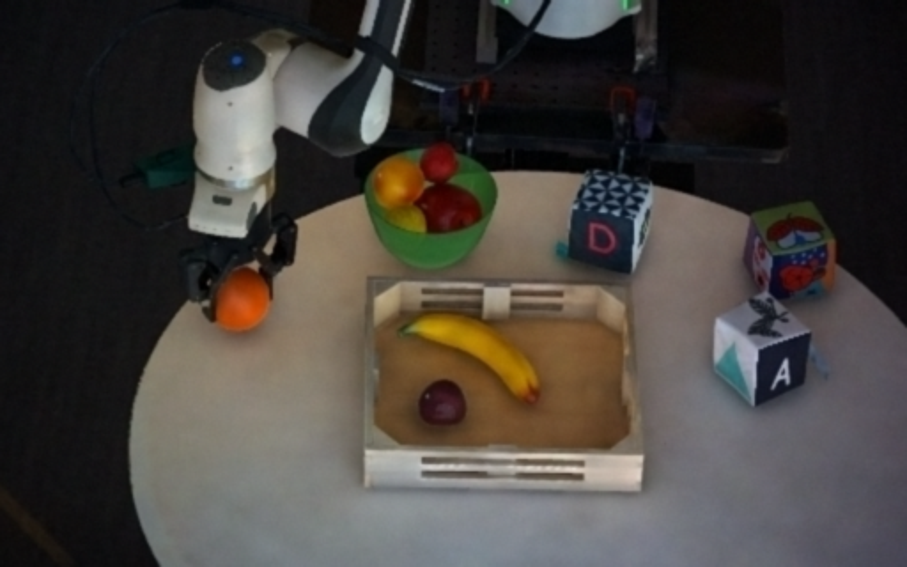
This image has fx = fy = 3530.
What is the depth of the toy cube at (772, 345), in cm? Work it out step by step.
Physical size ≈ 11.8 cm
Edges: (717, 372), (809, 329)
Size in pixels = sqrt((809 - 717)^2 + (372 - 329)^2) = 102 px
Depth = focal length * physical size / size in pixels = 3530 * 11.8 / 102 = 408.4 cm
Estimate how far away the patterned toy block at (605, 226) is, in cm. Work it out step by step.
Physical size ≈ 11.1 cm
Edges: (594, 265), (622, 173)
Size in pixels = sqrt((622 - 594)^2 + (265 - 173)^2) = 96 px
Depth = focal length * physical size / size in pixels = 3530 * 11.1 / 96 = 408.2 cm
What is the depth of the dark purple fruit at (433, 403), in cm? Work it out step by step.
Physical size ≈ 5.5 cm
Edges: (416, 403), (467, 403)
Size in pixels = 467 - 416 = 51 px
Depth = focal length * physical size / size in pixels = 3530 * 5.5 / 51 = 380.7 cm
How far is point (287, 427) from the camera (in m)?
3.869
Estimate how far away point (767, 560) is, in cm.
374.5
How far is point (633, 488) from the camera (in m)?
3.811
